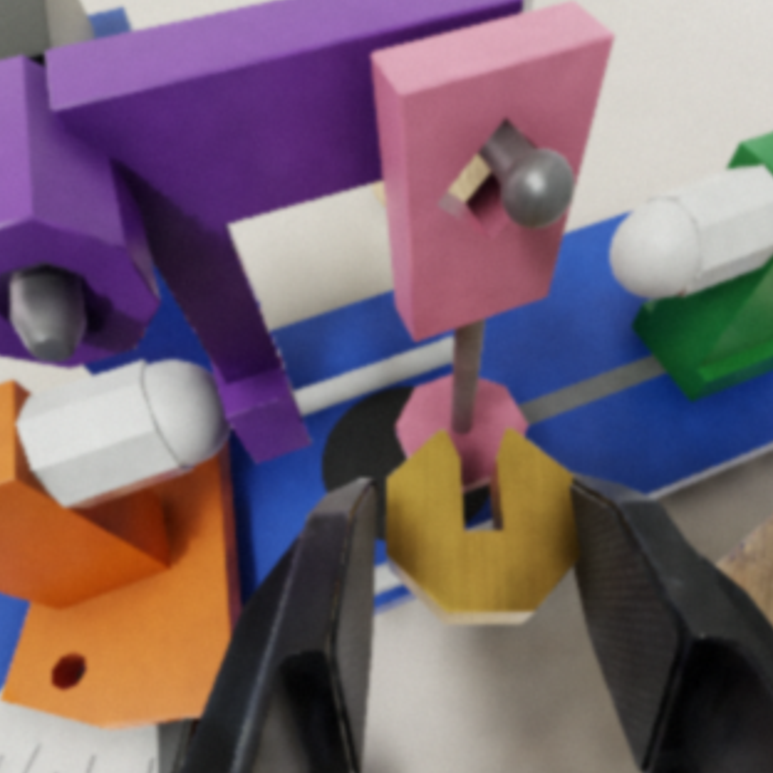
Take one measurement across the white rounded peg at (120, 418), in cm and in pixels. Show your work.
Actual size ≈ 2.3 cm
Opposite edges: (105, 371), (144, 488)
Size in the image = √((144 - 105)² + (488 - 371)²) = 123 px
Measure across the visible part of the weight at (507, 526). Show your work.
Actual size ≈ 3.4 cm
Opposite edges: (387, 526), (574, 526)
Size in the image = 574 - 387 = 187 px
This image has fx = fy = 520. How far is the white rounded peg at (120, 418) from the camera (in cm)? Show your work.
Depth = focal length × actual size / size in the image = 520 × 2.3 / 123 = 9.7 cm
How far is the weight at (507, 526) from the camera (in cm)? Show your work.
Depth = focal length × actual size / size in the image = 520 × 3.4 / 187 = 9.5 cm
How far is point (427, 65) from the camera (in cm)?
5.4
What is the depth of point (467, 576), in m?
0.091
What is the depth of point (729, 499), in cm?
16.2
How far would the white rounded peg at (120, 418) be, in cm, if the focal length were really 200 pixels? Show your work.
Depth = focal length × actual size / size in the image = 200 × 2.3 / 123 = 3.7 cm
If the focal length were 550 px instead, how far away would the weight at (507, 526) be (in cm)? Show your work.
Depth = focal length × actual size / size in the image = 550 × 3.4 / 187 = 10.0 cm
